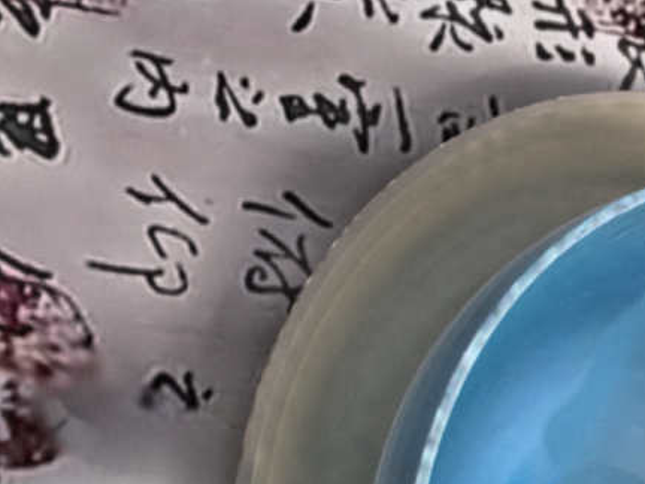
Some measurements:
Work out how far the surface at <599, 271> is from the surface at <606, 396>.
37 mm
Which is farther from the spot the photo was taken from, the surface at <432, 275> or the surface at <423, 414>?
the surface at <432, 275>
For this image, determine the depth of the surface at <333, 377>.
244 mm
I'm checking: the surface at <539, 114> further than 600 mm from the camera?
no
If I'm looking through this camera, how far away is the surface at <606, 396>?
256 mm
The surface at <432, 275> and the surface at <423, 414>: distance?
77 mm
